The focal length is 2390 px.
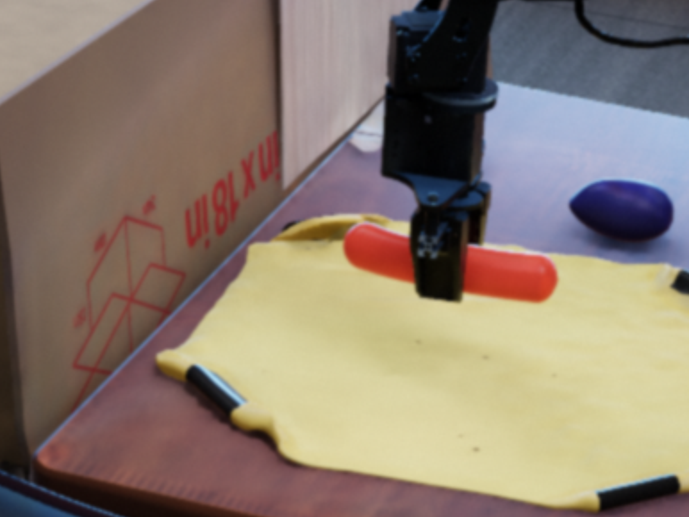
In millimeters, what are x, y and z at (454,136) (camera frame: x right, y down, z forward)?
(54, -61, 1186)

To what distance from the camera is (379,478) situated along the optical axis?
44.88 inches

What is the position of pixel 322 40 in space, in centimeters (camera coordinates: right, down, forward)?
(-1.4, -13.7, 149.7)

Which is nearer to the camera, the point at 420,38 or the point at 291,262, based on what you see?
the point at 420,38

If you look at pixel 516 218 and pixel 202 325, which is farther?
pixel 516 218

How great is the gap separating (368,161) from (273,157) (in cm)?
9.9

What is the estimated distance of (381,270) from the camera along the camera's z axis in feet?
4.038

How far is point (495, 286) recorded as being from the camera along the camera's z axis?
121.3 cm

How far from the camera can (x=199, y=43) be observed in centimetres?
132.2

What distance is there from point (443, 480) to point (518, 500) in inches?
1.46

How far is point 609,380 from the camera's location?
125.3 cm

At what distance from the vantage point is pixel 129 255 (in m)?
1.243

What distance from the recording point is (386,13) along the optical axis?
5.331 ft

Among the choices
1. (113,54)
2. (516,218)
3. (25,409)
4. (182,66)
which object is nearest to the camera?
(25,409)

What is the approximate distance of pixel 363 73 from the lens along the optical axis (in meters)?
1.588

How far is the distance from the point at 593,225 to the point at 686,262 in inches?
2.33

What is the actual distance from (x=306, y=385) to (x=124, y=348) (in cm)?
10.0
